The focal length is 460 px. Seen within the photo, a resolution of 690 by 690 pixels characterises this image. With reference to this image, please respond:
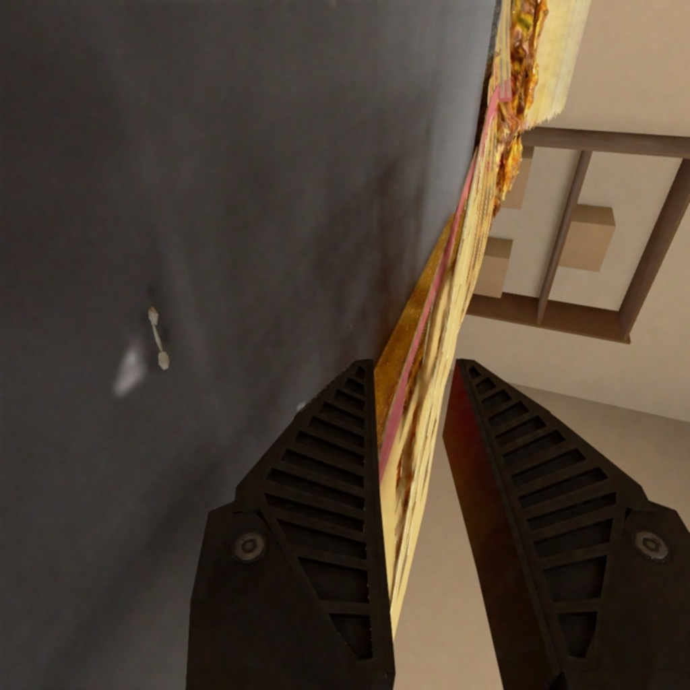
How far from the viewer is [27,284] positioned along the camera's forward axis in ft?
0.177

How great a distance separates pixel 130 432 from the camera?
0.076 meters

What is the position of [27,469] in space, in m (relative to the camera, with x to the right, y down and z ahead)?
(-0.041, 0.016, 0.059)

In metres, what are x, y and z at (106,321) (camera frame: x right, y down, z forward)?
(-0.034, -0.003, 0.066)

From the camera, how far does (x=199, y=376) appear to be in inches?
3.60

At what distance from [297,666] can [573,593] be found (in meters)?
0.041

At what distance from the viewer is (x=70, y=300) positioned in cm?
6.0

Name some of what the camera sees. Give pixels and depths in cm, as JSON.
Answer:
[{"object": "yellow cardboard sheet", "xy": [421, 499], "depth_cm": 34.5}]

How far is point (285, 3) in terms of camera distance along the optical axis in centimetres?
9.3

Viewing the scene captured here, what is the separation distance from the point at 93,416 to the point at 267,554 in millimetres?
34

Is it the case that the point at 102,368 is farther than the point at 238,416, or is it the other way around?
the point at 238,416

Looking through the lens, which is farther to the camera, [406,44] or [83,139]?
[406,44]

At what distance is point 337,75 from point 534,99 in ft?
3.215

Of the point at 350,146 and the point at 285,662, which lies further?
the point at 350,146

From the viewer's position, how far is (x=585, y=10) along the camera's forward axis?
2.656 ft

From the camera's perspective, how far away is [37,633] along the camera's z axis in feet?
0.217

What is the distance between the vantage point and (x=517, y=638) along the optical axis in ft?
0.237

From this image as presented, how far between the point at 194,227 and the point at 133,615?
0.240ft
